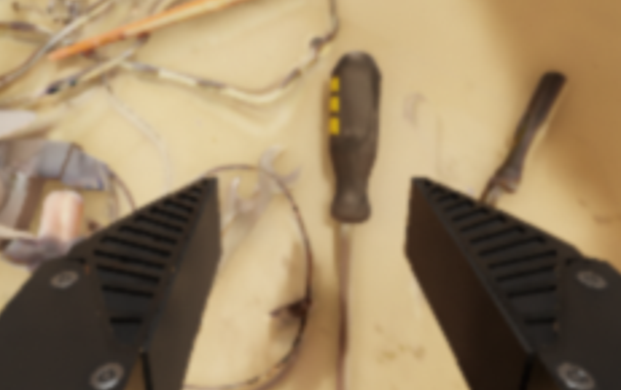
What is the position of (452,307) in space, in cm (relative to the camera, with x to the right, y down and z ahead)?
(3.1, 2.3, 10.1)

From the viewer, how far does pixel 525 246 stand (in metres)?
0.098

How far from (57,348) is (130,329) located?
0.035 ft

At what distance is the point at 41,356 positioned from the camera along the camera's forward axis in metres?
0.065

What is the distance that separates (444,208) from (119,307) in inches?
3.09

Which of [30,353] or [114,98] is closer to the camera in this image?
[30,353]

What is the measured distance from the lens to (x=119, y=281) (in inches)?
3.26

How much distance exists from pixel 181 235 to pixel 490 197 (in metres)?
0.197

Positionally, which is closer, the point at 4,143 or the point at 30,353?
the point at 30,353

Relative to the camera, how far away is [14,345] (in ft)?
0.219

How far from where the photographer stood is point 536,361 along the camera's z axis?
0.070m

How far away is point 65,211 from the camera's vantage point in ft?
0.715

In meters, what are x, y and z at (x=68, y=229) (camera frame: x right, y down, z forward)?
(-0.132, 0.015, 0.219)

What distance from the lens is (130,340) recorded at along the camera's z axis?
7.0cm

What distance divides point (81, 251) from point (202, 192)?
34 mm

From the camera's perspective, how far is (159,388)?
74mm
